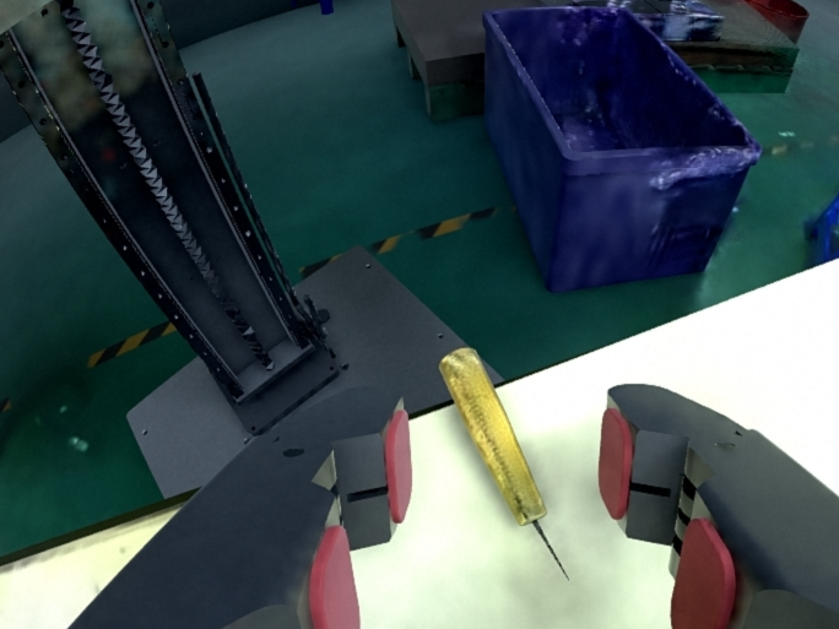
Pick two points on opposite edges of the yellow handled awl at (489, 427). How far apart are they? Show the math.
True size ≈ 9.2 cm
Edges: (452, 351), (550, 551)
Size in pixels = √((550 − 452)² + (551 − 351)²) = 223 px
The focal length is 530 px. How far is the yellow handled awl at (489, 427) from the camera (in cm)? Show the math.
Distance = focal length × true size / size in pixels = 530 × 9.2 / 223 = 21.9 cm
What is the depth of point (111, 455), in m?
1.142
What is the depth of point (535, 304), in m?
1.350
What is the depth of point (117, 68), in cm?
32.4
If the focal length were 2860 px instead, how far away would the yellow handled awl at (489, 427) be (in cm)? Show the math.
Distance = focal length × true size / size in pixels = 2860 × 9.2 / 223 = 118.0 cm
